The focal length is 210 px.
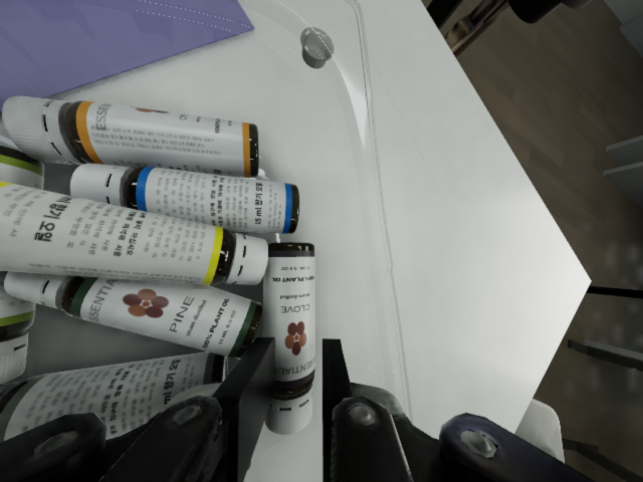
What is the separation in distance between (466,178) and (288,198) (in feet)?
0.48

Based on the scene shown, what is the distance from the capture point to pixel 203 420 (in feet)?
0.13

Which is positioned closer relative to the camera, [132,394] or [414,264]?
[132,394]

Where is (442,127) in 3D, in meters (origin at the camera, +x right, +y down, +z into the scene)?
(0.091, -0.086, 0.158)

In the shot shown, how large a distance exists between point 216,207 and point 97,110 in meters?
0.05

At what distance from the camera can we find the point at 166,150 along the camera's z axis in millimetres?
80

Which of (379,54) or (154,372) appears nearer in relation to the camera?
(154,372)

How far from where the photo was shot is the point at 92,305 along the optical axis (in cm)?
6.9

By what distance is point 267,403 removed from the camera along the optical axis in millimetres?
73

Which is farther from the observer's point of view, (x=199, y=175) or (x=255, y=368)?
(x=199, y=175)

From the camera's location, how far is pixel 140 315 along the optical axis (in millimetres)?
73

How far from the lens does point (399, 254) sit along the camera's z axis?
0.452ft

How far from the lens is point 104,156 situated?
77 mm

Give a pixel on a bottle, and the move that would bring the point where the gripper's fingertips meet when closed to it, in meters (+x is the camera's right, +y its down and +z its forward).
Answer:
(291, 408), offset (-0.003, 0.019, 0.001)

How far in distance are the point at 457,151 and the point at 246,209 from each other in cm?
16.4

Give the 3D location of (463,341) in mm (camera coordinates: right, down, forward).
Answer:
(101, 71, 149)

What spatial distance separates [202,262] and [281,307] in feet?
0.12

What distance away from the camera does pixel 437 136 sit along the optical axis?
0.512 ft
